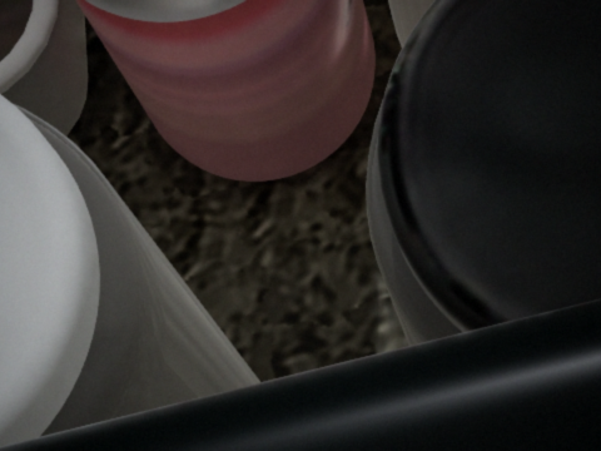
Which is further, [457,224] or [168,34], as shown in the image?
[168,34]

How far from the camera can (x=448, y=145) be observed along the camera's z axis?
403 millimetres

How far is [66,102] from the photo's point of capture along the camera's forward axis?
1.907ft

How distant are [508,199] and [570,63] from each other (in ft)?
0.093

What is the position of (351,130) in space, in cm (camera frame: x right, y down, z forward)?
(1.4, -2.5, 59.1)

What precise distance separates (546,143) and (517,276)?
0.025m

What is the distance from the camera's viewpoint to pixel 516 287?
39.5 cm

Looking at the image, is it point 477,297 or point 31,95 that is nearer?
point 477,297

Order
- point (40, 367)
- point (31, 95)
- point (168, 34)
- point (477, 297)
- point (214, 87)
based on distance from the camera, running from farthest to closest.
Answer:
point (31, 95), point (214, 87), point (168, 34), point (477, 297), point (40, 367)

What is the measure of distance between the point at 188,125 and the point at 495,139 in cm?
16.1

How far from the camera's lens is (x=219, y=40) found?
486mm

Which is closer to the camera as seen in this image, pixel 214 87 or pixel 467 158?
pixel 467 158

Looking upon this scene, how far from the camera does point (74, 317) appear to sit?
0.349m

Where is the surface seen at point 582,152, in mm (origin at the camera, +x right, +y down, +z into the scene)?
(52, -13, 400)

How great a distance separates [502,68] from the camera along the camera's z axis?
406 mm

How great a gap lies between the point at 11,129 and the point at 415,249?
3.28 inches

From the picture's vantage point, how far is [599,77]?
0.403 m

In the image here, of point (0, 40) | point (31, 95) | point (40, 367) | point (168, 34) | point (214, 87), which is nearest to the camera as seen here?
point (40, 367)

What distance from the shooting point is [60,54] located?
55.4 centimetres

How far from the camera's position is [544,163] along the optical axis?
1.313 ft

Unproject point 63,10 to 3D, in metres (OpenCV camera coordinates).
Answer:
(-0.060, -0.055, 0.557)
